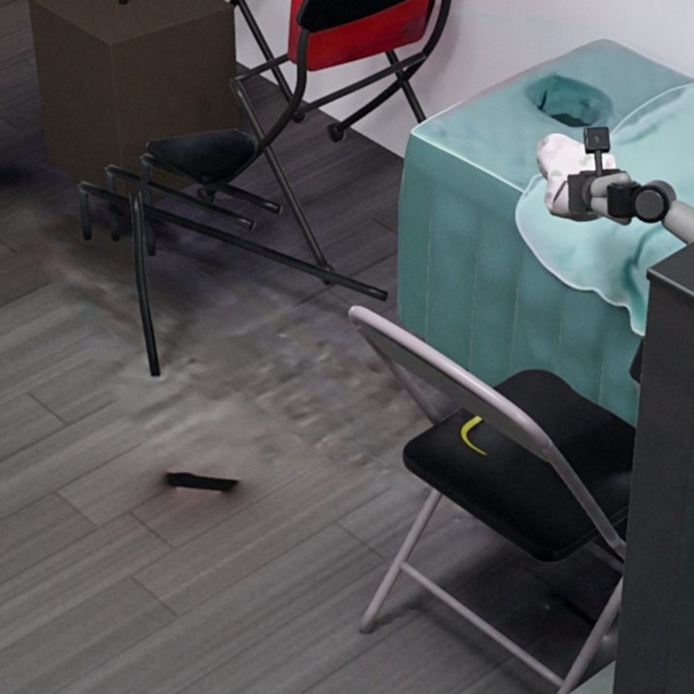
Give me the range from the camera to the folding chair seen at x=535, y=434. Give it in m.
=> 3.15
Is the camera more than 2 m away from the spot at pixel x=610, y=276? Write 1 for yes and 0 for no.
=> 1
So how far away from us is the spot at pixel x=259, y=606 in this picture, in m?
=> 3.95
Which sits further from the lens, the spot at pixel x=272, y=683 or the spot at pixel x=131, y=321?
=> spot at pixel x=131, y=321
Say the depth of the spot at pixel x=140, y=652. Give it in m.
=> 3.86
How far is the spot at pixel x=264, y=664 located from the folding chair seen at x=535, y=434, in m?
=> 0.94
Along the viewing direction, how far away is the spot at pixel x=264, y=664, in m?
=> 3.83
